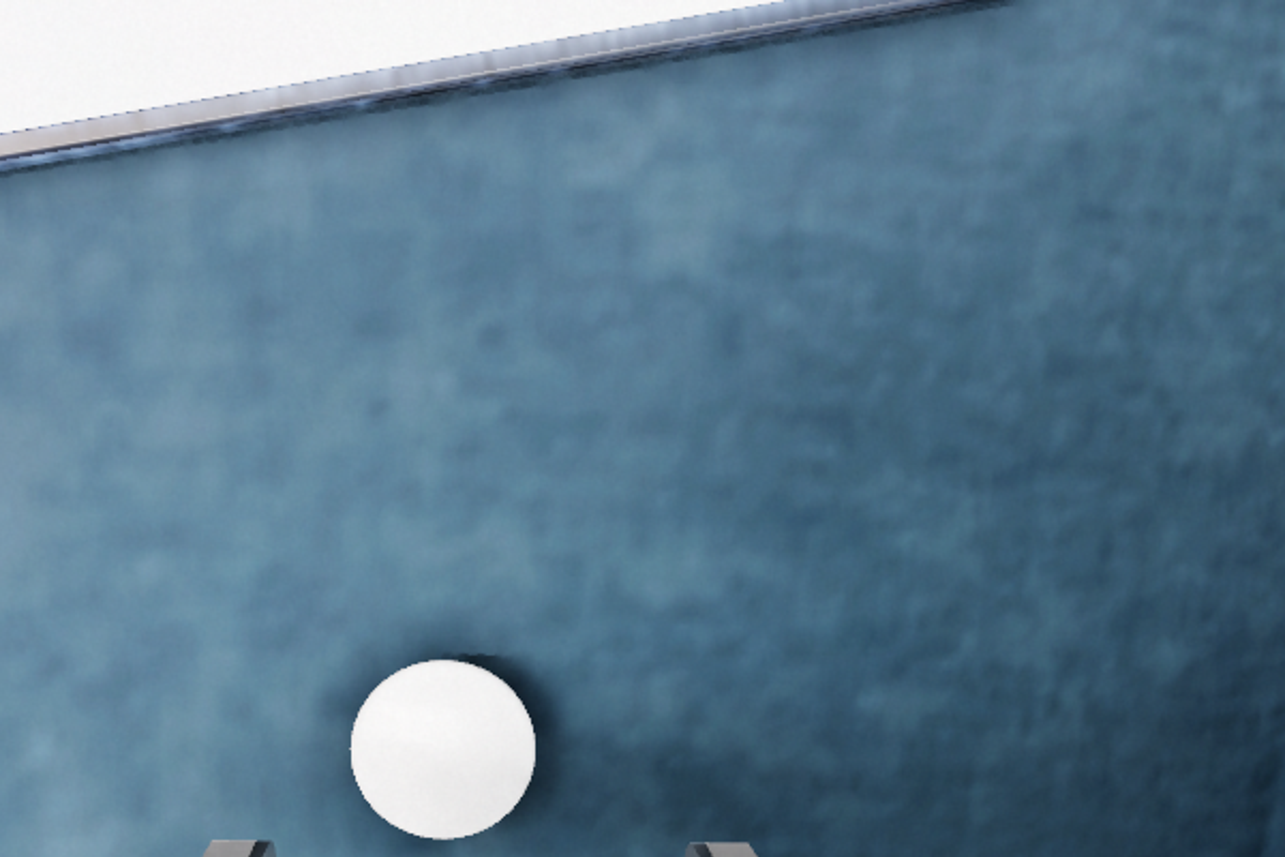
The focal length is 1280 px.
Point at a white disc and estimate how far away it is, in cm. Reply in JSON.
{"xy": [431, 770], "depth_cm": 19.4}
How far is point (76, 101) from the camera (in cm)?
18.1
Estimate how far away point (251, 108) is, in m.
0.182
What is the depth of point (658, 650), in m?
0.205
